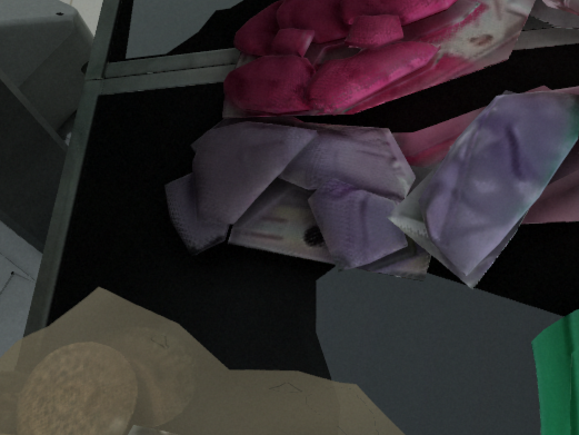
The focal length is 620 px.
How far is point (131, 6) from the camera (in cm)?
33.6
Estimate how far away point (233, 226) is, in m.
0.25
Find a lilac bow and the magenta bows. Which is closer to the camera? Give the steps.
Lilac bow: at (460, 220), depth ≈ 20.0 cm
Magenta bows: at (299, 40), depth ≈ 26.4 cm
Depths: 20.0 < 26.4
Answer: lilac bow
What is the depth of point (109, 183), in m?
0.28
